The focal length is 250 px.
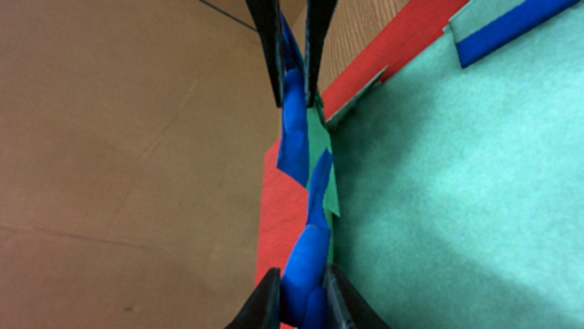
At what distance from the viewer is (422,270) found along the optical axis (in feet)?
0.515

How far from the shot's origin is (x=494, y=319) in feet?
0.397

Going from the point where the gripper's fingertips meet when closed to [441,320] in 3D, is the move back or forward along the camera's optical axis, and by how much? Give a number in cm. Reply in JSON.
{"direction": "forward", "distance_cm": 4.9}

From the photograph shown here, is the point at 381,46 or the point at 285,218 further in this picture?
the point at 285,218

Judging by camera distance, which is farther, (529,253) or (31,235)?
(31,235)

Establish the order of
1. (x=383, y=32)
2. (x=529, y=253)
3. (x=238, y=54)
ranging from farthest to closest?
1. (x=238, y=54)
2. (x=383, y=32)
3. (x=529, y=253)

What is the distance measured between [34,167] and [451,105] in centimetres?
56.0

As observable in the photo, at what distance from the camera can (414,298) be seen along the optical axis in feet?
0.514

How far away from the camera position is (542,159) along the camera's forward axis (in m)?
0.122

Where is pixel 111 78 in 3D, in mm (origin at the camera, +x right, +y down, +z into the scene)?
(-373, -178, 519)

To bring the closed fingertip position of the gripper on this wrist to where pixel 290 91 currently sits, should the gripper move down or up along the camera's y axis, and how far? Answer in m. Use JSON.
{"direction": "up", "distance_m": 0.080}

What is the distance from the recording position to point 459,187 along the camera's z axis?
0.152 m

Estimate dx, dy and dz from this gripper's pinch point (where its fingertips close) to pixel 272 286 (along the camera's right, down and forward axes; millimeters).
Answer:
(-10, -7, -17)

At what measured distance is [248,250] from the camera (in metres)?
0.515

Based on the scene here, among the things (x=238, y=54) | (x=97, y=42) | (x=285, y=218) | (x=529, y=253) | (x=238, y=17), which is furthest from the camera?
(x=238, y=17)

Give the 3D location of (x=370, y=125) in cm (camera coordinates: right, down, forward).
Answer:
(7.3, -3.7, 23.6)

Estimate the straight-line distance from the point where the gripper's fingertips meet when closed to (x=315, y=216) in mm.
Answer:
27

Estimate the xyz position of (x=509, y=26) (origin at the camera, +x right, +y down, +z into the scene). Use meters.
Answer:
(0.128, -0.081, 0.148)

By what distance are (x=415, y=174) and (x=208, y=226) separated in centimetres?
42.0

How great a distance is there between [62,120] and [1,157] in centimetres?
9.7

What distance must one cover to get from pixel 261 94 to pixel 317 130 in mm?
581

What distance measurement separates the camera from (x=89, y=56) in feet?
1.689

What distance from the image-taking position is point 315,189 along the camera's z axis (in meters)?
0.112

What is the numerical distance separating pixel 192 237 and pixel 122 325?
0.155 meters

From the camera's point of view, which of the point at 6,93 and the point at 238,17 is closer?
the point at 6,93

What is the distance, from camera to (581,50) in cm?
12.0

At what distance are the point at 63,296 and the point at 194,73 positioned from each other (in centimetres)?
50.8
